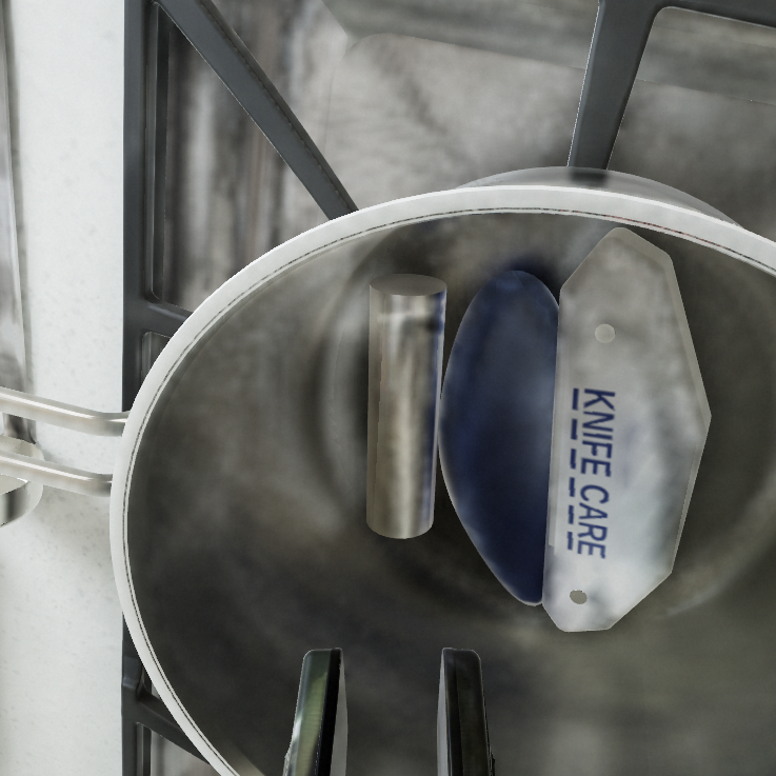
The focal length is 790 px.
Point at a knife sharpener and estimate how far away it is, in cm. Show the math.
Position in the image: (544, 493)
Endpoints: (534, 276), (621, 617)
Apparent span = sqrt((621 - 534)^2 + (617 - 276)^2) = 352 px
Real span ≈ 10.5 cm
Distance = focal length * real span / apparent span = 790 * 10.5 / 352 = 23.6 cm
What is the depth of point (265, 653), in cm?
21.0
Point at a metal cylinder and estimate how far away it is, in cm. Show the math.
Position in the image: (411, 455)
Endpoints: (403, 539), (408, 273)
Apparent span = sqrt((408 - 403)^2 + (539 - 273)^2) = 266 px
Real span ≈ 8.3 cm
Distance = focal length * real span / apparent span = 790 * 8.3 / 266 = 24.7 cm
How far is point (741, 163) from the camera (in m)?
0.27
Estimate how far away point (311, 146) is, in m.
0.23
